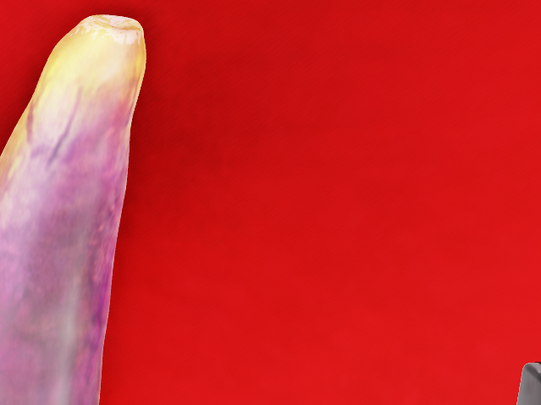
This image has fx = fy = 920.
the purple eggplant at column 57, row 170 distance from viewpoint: 21 centimeters
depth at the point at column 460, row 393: 30 centimeters
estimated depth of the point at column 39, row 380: 24 centimeters
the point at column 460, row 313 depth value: 28 centimeters
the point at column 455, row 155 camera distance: 25 centimeters
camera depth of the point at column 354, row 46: 24 centimeters
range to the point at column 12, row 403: 24 centimeters
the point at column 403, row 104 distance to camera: 25 centimeters
